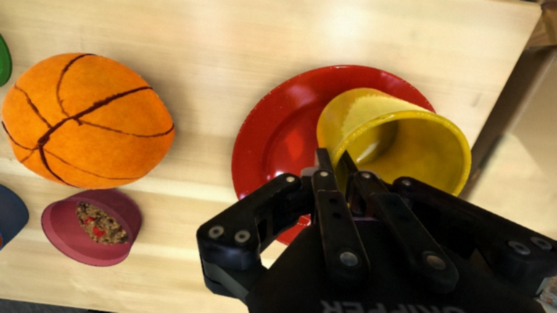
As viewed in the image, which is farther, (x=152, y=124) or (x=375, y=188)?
(x=152, y=124)

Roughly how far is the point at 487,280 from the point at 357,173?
2.51 inches

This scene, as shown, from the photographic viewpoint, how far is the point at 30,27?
0.251 m

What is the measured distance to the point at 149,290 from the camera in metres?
0.427

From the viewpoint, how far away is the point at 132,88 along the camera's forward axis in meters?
0.213

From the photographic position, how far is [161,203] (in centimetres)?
34.3

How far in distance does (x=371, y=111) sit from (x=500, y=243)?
0.283ft

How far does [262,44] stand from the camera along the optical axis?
0.249m

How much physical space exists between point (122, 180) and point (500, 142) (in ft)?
1.463

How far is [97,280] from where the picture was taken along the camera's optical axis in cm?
42.1

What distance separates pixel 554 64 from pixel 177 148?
0.448 m

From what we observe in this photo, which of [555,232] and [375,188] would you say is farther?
[555,232]

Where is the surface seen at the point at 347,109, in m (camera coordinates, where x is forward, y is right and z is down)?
(0.167, 0.051, -0.035)

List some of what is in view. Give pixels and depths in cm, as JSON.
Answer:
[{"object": "orange ball", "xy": [125, 128], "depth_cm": 20.2}, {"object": "pink bowl", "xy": [86, 252], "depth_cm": 34.2}]

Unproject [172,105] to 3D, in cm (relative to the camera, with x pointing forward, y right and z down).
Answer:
(28.0, -13.1, -6.3)

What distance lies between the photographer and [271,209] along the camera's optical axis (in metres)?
0.102

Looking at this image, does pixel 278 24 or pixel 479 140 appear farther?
pixel 479 140

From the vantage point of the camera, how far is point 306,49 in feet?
0.817
